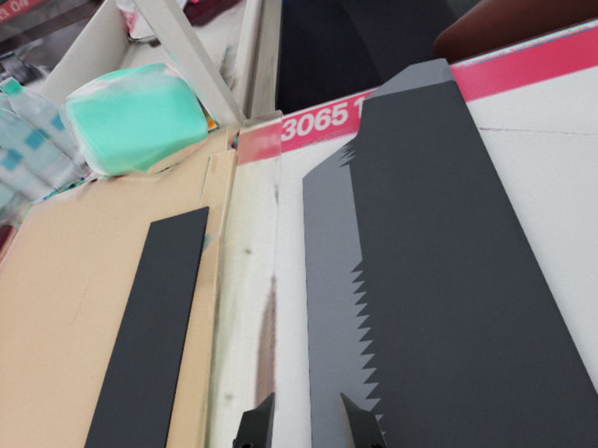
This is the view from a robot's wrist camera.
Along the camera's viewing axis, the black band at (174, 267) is fifteen inches out.
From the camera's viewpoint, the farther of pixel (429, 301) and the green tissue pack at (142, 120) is the green tissue pack at (142, 120).
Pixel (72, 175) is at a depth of twenty-nine inches.
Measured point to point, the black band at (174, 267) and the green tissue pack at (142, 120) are eight inches apart.
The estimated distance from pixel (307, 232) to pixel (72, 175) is twenty-five inches.
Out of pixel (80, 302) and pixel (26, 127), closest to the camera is pixel (80, 302).
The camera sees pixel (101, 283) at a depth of sixteen inches.
